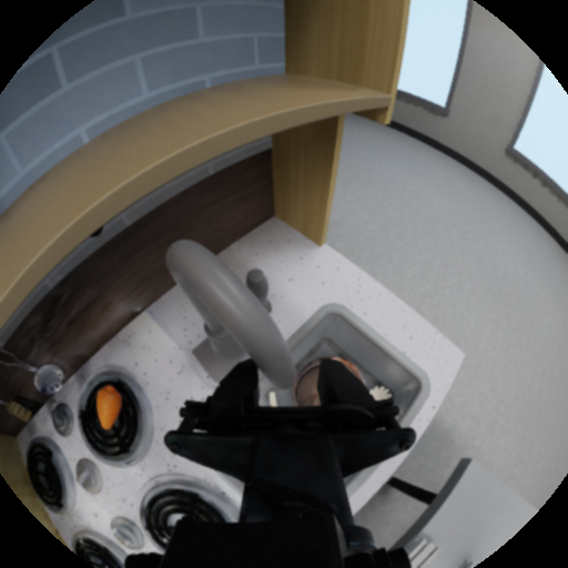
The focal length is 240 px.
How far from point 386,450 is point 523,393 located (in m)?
1.430

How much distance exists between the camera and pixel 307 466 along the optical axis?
5.5 cm

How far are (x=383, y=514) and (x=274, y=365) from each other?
966mm

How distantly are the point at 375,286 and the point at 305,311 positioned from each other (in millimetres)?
110

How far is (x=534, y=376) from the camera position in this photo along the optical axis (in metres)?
0.695

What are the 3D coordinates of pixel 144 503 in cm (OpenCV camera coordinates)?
(-16.0, 25.3, 15.1)

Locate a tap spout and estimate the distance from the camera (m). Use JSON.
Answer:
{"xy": [208, 290], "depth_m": 0.089}

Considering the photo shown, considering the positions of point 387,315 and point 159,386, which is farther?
point 387,315

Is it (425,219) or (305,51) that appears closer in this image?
(305,51)

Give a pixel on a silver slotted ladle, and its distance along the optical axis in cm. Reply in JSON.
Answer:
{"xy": [60, 372], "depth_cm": 20.5}

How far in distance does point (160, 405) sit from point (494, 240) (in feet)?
6.667

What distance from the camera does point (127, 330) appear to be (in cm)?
28.6

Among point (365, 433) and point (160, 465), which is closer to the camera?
point (365, 433)

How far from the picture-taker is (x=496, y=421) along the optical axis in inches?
24.76

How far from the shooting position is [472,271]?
3.530 ft

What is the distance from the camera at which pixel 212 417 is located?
8.5 cm

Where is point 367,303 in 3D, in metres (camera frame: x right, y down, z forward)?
(0.115, 0.027, 0.307)

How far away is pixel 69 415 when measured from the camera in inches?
7.94

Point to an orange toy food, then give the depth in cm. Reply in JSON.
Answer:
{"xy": [104, 398], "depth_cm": 18.7}

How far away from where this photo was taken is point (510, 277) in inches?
41.28
